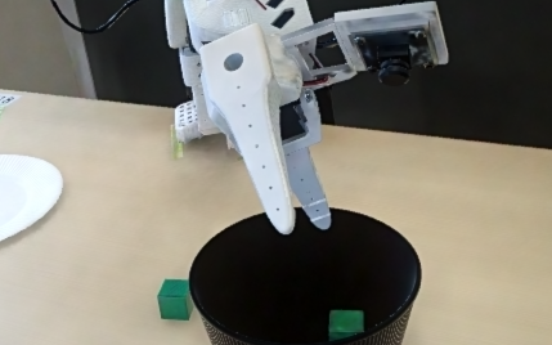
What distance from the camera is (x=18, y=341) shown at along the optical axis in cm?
49.8

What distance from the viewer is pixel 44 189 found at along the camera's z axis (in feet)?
2.21

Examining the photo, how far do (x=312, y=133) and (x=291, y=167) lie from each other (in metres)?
0.03

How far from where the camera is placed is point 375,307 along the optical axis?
466mm

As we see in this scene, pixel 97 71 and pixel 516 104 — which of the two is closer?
pixel 516 104

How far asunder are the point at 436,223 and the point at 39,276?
311 millimetres

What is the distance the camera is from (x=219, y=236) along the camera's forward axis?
44.8 centimetres

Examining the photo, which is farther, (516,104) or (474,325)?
(516,104)

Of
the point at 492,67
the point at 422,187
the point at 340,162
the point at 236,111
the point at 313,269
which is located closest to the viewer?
the point at 236,111

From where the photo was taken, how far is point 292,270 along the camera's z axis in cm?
48.3

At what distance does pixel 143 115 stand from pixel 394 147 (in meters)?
0.28

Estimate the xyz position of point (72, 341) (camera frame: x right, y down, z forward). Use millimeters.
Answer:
(-138, 115, 495)

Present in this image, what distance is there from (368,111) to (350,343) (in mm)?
842

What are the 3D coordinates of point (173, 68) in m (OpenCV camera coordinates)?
(-0.177, -0.178, 1.280)

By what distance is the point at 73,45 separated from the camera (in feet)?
4.37

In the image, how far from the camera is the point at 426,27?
13.91 inches

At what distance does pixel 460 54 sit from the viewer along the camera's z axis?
1084 mm
